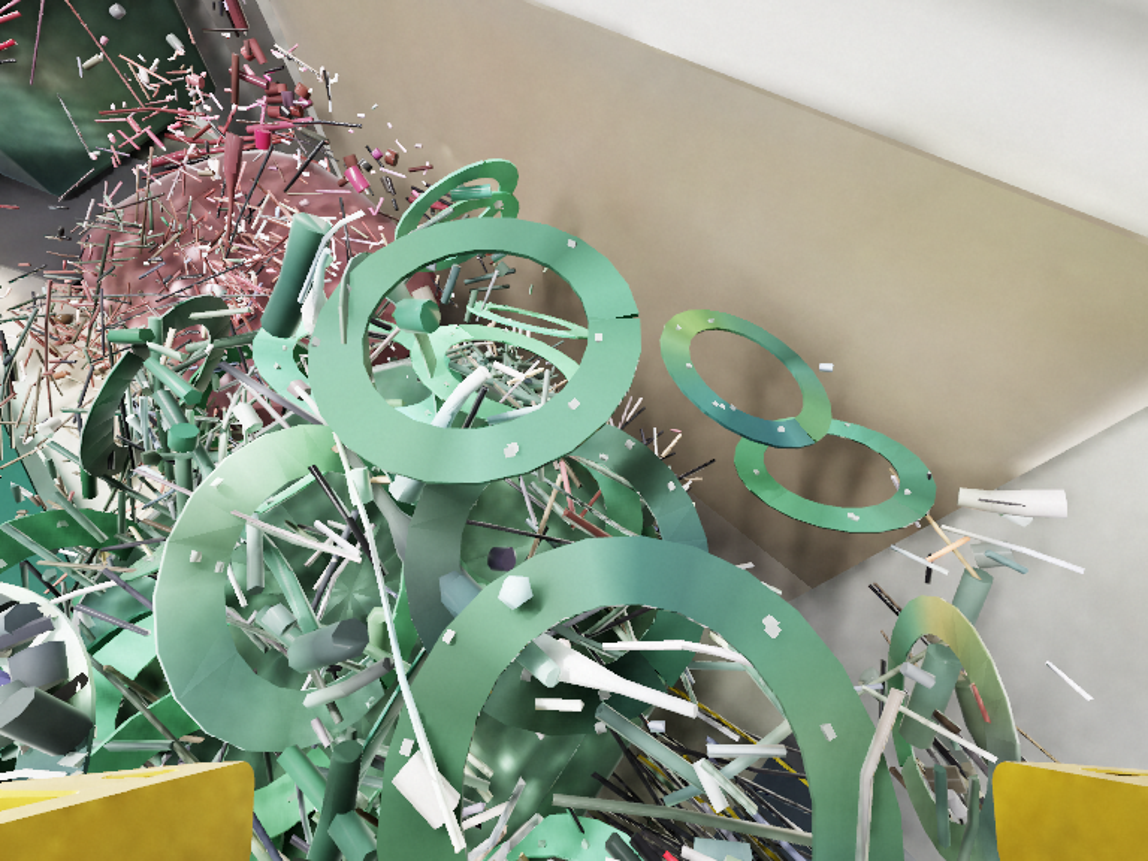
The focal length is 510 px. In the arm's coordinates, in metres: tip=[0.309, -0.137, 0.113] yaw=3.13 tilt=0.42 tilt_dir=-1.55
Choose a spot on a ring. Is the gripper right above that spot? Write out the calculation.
Ring: at (591, 577)
Going straight down, the gripper lands at: (603, 750)
Offset right in the image ≈ -0.004 m
Offset up in the image ≈ 0.029 m
Image right, in the arm's axes = (cos(yaw), sin(yaw)) = (cos(3.13), sin(3.13)) = (-1.000, 0.012)
Image up, in the arm's axes = (-sin(yaw), cos(yaw)) = (-0.012, -1.000)
Move = offset right × image right + offset up × image up = -0.004 × (-1.000, 0.012) + 0.029 × (-0.012, -1.000) = (0.004, -0.029) m
Goal = tip + move = (0.309, -0.137) + (0.004, -0.029) = (0.313, -0.166) m
Distance to move = √(0.004² + (-0.029)²) = 0.029 m
Lined up (within 0.02 m)? 0.029 ≥ 0.02, so no
